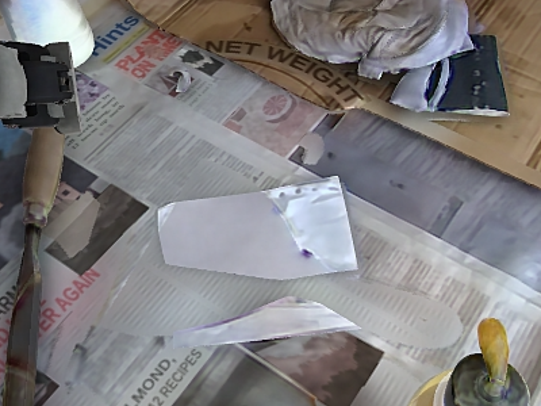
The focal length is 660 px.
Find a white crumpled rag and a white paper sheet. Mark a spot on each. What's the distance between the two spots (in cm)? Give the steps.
White crumpled rag: at (405, 15), depth ≈ 57.4 cm
White paper sheet: at (307, 241), depth ≈ 47.5 cm
Gap in the image plane ≈ 20.9 cm
Depth gap = 57.4 - 47.5 = 9.9 cm
Straight-line distance = √(gap in the image plane² + depth gap²) = √(20.9² + 9.9²) = 23.1 cm
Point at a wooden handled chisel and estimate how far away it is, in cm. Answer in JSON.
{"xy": [38, 180], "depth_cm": 47.9}
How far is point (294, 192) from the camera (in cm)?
49.7
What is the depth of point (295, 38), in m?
0.580
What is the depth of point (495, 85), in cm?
53.7
